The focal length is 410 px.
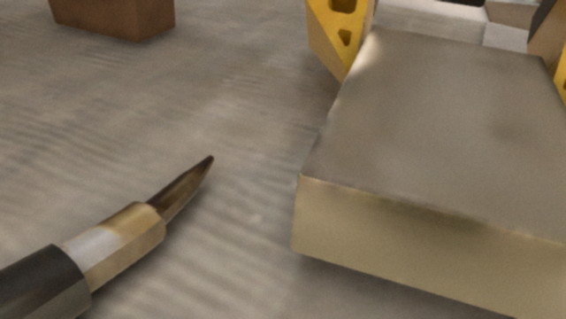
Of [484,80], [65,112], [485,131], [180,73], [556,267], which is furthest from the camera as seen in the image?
[180,73]

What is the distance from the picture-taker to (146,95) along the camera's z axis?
18.6 cm

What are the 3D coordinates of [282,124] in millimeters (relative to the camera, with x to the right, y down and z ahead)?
(0, -15, 174)

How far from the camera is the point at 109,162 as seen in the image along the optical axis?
0.14 metres

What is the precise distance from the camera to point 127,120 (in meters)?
0.17

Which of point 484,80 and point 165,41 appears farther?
point 165,41

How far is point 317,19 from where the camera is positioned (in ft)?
0.53

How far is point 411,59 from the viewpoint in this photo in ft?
0.47

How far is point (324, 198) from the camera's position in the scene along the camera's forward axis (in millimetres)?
85

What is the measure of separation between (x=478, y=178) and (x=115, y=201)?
101mm

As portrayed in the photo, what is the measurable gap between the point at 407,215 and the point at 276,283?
4.2 centimetres

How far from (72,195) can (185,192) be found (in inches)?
1.52

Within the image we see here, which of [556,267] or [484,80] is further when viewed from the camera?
[484,80]

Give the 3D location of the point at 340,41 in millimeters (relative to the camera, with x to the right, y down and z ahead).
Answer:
(22, -45, 158)

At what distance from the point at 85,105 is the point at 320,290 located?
12.8 cm

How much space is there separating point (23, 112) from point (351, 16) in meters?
0.14

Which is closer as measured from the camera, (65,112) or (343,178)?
(343,178)

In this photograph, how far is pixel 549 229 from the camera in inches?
3.02

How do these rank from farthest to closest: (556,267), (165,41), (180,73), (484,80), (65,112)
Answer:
(165,41), (180,73), (65,112), (484,80), (556,267)

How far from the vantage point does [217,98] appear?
0.619 ft

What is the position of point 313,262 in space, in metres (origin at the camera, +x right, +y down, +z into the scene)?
(0.008, 0.028, 0.113)

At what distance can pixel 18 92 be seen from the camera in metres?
0.18

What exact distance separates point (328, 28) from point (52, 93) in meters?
0.12
